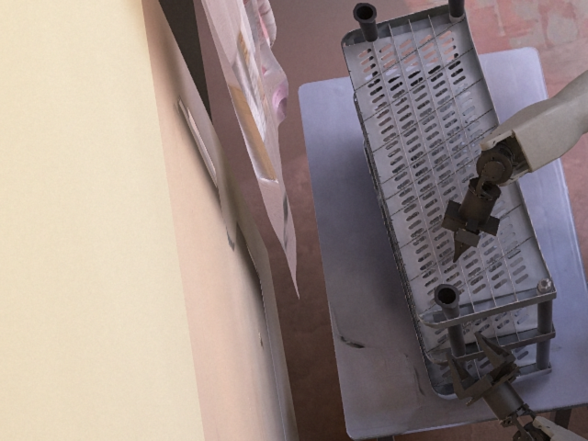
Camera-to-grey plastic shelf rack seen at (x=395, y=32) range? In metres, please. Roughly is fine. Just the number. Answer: 3.2
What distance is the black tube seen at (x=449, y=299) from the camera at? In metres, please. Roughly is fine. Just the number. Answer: 2.9
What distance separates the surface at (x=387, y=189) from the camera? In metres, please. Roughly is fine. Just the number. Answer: 3.0
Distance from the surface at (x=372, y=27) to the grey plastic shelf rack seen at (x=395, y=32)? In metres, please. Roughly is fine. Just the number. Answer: 0.1
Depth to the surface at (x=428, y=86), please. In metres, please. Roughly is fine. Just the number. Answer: 3.1
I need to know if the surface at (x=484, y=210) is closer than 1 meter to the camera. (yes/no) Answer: No
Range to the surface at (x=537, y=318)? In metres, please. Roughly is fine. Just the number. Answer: 3.2
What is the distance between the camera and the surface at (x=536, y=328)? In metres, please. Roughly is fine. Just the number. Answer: 3.2
